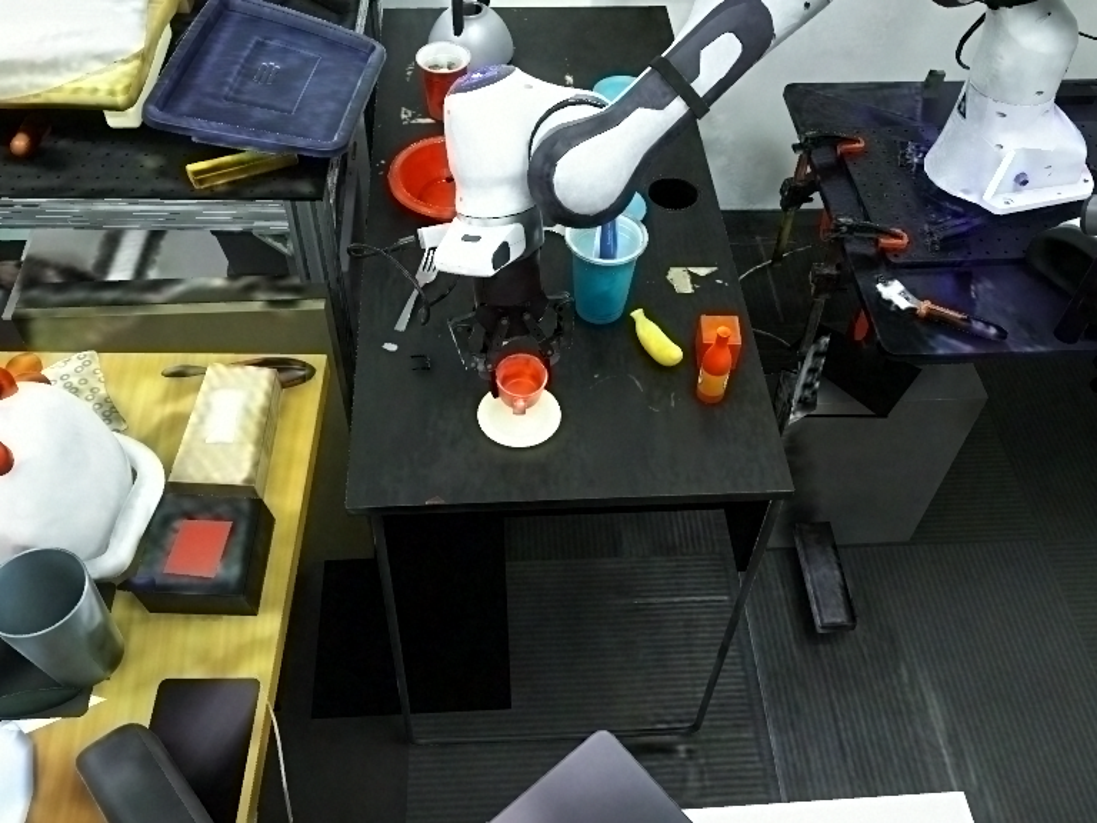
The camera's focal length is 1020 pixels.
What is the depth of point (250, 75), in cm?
140.5
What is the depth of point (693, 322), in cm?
130.5
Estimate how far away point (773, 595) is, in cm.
190.7
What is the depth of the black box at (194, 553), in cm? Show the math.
Real size ≈ 11.8 cm
Endpoints: (142, 551), (268, 558)
Apparent size = √((268 - 142)² + (558 - 551)²) = 126 px
Depth = focal length × real size / apparent size = 1020 × 11.8 / 126 = 95.5 cm
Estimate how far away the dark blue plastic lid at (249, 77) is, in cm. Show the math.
Real size ≈ 26.9 cm
Endpoints: (174, 52), (362, 115)
Apparent size = √((362 - 174)² + (115 - 52)²) = 198 px
Depth = focal length × real size / apparent size = 1020 × 26.9 / 198 = 138.6 cm
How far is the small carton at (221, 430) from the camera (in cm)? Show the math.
Real size ≈ 9.1 cm
Endpoints: (187, 424), (273, 440)
Apparent size = √((273 - 187)² + (440 - 424)²) = 87 px
Depth = focal length × real size / apparent size = 1020 × 9.1 / 87 = 106.7 cm
